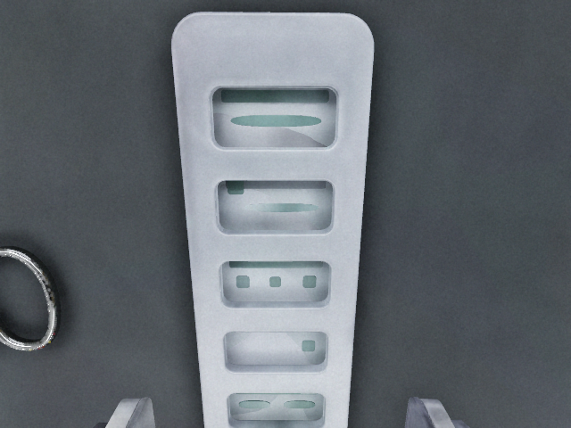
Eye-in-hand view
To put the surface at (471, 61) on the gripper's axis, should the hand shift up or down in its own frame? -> In the end effector's frame, pointing straight at the surface at (471, 61) requires the gripper to move up.
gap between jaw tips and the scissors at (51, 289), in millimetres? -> That's about 81 millimetres.
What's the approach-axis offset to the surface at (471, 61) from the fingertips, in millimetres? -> Around 24 millimetres forward.
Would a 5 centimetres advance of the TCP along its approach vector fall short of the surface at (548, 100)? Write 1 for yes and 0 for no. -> 0
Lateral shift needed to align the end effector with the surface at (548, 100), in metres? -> Estimate: 0.075 metres right.
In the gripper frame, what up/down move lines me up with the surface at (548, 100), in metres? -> In the tool frame, the vertical correction needed to align with the surface at (548, 100) is 0.083 metres up.
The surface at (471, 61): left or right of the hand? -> Confirmed: right.
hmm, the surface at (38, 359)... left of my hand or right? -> My answer: left.
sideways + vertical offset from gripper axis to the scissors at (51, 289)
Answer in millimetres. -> Move the gripper 74 millimetres left and 25 millimetres up.
